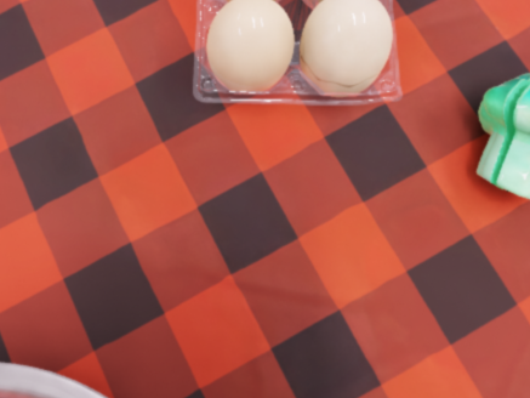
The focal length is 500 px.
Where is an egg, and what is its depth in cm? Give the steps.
Pixel: (241, 41)
Edge pixels: (207, 43), (294, 43)
Apparent size = 294 − 207 = 87 px
Actual size ≈ 4.2 cm
Distance from the camera = focal length × actual size ÷ apparent size = 500 × 4.2 ÷ 87 = 24.1 cm
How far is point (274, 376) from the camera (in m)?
0.250
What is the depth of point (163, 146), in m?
0.283
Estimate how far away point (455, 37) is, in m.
0.291
